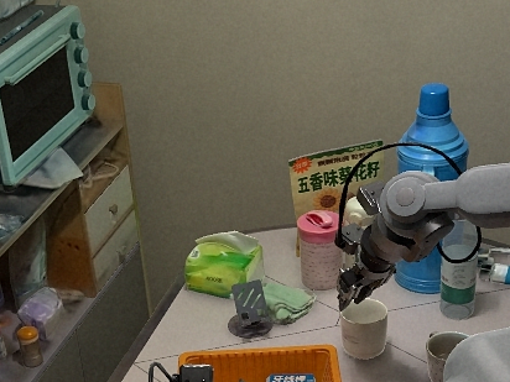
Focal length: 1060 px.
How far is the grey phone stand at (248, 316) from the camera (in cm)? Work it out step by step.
Physical span ≈ 10.2 cm
Endpoints: (242, 283), (253, 338)
Span in pixels = √((253 - 242)² + (338 - 283)²) = 56 px
Depth = focal length × physical span / span in pixels = 1060 × 10.2 / 56 = 193.1 cm
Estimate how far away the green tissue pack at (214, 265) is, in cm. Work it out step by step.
Physical span ≈ 15.3 cm
Endpoints: (184, 265), (263, 265)
Span in pixels = 263 - 184 = 79 px
Depth = focal length × physical span / span in pixels = 1060 × 15.3 / 79 = 205.3 cm
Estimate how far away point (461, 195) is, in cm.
142.3
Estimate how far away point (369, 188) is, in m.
1.575
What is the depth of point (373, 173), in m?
2.030
